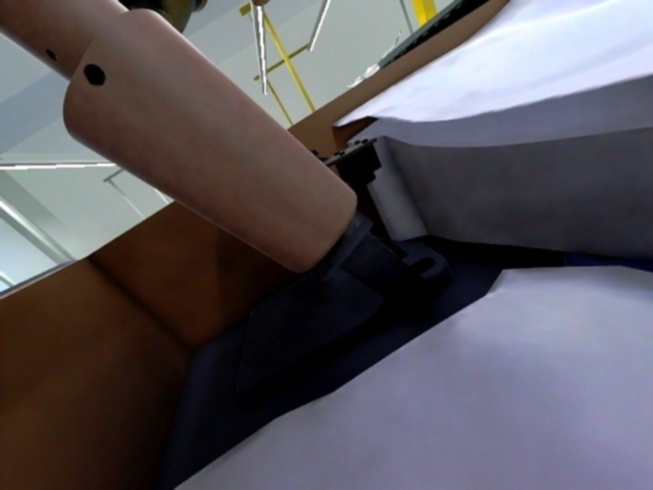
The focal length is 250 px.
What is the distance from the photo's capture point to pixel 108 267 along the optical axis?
0.874 ft

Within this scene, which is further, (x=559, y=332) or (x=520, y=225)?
(x=520, y=225)

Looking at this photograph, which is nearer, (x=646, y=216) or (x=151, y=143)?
(x=151, y=143)

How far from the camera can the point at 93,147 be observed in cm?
8.3

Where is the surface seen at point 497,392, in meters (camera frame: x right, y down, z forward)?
(0.052, 0.045, 0.075)

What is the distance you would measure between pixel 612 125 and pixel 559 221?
0.164 ft

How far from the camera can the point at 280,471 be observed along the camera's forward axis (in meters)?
0.088

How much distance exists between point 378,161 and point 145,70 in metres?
0.120

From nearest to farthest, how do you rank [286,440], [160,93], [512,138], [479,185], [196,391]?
[160,93], [286,440], [512,138], [479,185], [196,391]

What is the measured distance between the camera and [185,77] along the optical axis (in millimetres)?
77

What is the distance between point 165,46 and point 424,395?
14.0 centimetres

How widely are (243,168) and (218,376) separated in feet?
0.793

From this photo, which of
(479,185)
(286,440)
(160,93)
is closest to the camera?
(160,93)

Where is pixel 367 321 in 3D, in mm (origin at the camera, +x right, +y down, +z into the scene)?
(32, 59, 190)

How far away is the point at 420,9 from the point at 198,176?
114.2 centimetres

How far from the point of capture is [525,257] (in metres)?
0.176

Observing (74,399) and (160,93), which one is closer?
(160,93)

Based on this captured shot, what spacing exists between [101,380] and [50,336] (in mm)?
49

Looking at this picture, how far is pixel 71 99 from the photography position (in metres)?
0.072

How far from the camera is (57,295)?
20.6 centimetres

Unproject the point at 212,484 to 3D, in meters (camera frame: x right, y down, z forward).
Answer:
(-0.047, 0.098, 0.101)

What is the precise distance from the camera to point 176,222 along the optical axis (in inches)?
10.53

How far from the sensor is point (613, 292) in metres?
0.087
